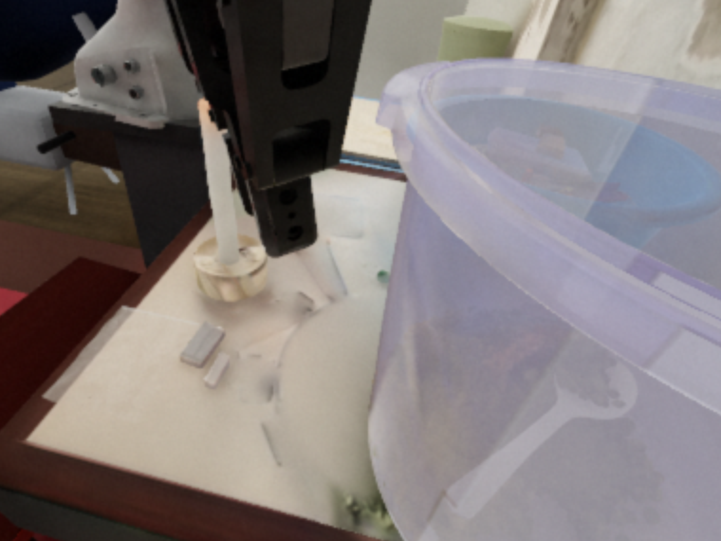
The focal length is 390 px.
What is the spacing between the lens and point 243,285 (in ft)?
0.908

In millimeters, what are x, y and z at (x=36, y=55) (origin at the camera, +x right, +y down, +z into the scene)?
(-916, -605, 1011)

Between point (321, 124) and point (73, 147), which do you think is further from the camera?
point (73, 147)

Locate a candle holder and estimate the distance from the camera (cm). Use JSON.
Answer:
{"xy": [219, 270], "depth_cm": 27.6}

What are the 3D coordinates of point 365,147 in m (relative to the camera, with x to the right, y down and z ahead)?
(0.003, -0.274, 0.884)

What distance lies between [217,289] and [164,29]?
36.1 centimetres

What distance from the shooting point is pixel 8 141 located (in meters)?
1.138

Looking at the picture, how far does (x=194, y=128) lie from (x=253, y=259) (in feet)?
0.933

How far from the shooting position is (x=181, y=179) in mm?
537

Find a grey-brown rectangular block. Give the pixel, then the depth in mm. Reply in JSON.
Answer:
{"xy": [200, 355], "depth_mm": 236}

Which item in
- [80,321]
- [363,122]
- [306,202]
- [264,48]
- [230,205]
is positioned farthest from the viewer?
[363,122]

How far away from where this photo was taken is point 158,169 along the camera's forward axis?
20.85 inches

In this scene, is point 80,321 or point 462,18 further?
point 462,18

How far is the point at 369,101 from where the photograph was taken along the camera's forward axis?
1.141 m

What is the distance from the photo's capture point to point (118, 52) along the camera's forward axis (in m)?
0.445

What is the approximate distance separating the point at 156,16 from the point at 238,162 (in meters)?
0.450

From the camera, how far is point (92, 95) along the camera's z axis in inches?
19.17

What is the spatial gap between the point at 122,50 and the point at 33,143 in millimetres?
1030

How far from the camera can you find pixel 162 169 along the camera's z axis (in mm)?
529
